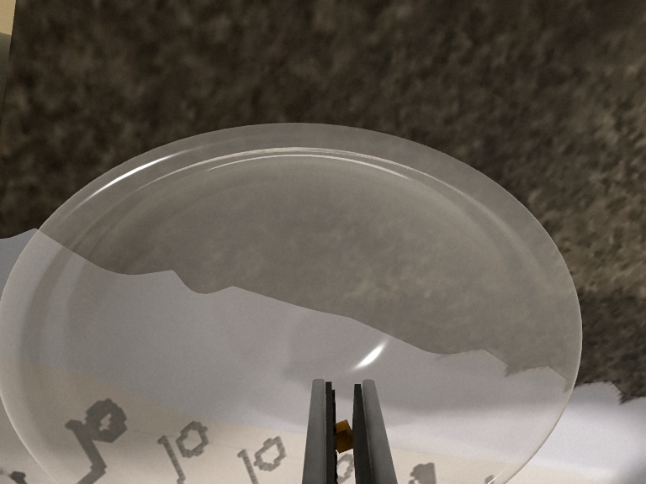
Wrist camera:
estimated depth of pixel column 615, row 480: 20.6 centimeters.
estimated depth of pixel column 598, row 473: 20.3 centimeters.
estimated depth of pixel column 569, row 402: 18.3 centimeters.
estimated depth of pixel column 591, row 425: 19.0 centimeters.
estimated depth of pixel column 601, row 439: 19.4 centimeters.
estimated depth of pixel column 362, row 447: 9.7 centimeters.
